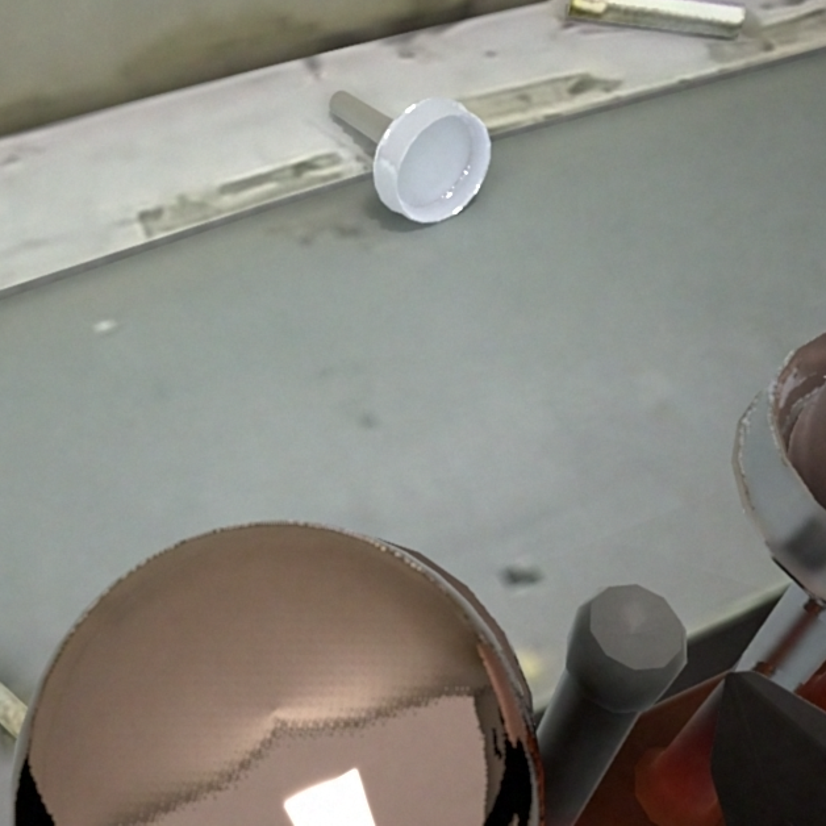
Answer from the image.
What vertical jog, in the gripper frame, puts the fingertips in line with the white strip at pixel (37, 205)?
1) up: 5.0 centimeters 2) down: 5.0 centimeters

2

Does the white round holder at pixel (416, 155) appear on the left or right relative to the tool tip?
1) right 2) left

1

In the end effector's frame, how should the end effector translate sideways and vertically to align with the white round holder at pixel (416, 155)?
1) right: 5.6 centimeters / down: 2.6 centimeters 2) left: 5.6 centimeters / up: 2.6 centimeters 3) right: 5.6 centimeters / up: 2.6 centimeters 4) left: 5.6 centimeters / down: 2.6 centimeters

1

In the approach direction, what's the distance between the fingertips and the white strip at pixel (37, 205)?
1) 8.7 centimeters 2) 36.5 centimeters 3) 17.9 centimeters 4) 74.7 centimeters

2

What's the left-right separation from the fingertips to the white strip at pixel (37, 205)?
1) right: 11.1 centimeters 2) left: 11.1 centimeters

2

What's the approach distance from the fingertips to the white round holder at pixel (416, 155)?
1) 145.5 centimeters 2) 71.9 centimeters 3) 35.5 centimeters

3

